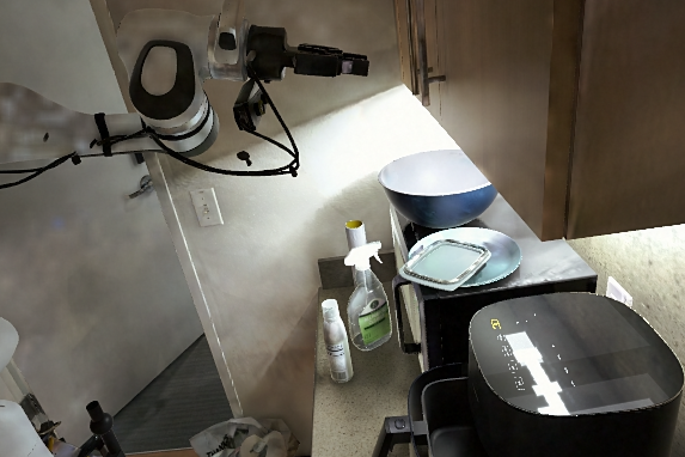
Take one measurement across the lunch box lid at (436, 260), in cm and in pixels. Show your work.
Real size ≈ 14.5 cm
Endpoints: (410, 254), (480, 272)
Size in pixels = √((480 - 410)² + (272 - 254)²) = 72 px
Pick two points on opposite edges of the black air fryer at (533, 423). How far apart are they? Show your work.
Real size ≈ 40.9 cm
Endpoints: (407, 400), (671, 448)
Size in pixels = √((671 - 407)² + (448 - 400)²) = 268 px
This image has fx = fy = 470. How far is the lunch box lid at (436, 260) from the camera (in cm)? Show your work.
Distance = focal length × real size / size in pixels = 470 × 14.5 / 72 = 94.7 cm
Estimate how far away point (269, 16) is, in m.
1.12
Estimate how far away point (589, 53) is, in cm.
34.5
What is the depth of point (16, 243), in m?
1.81
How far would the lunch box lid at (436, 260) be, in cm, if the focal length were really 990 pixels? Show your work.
Distance = focal length × real size / size in pixels = 990 × 14.5 / 72 = 199.4 cm
